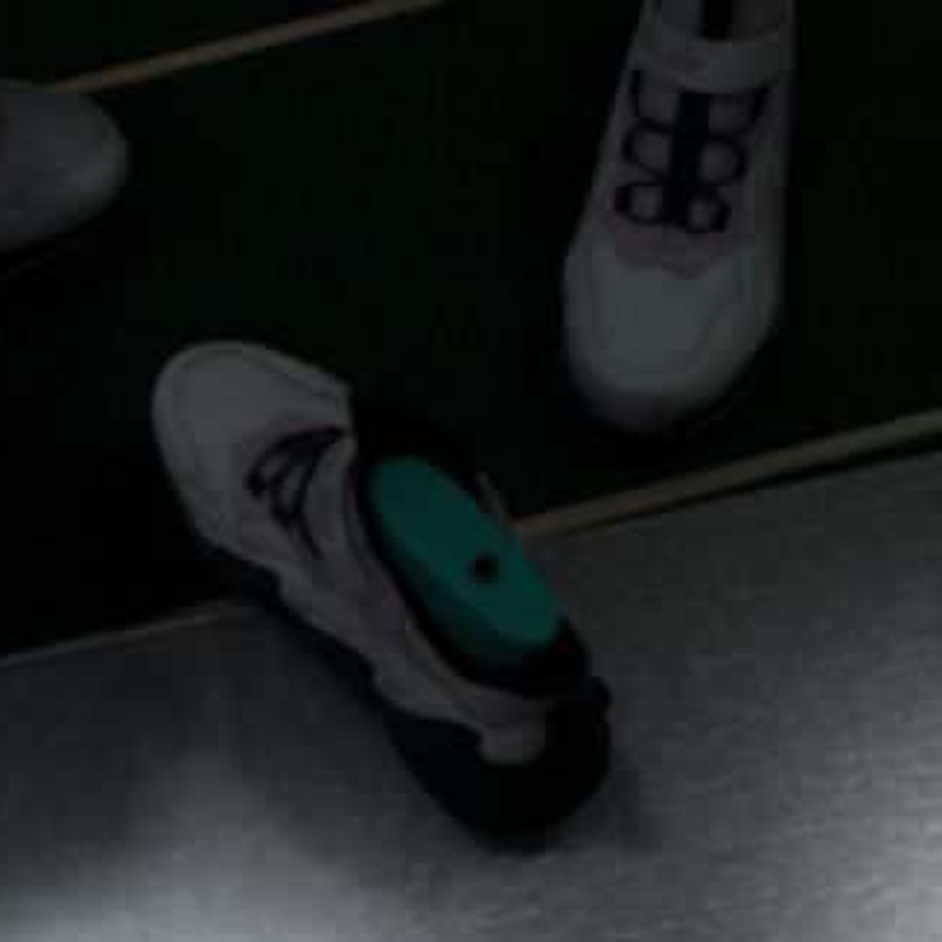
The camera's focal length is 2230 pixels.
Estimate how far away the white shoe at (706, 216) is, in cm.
105.5
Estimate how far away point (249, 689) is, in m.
0.963
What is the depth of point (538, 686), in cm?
80.8
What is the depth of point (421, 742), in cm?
90.0
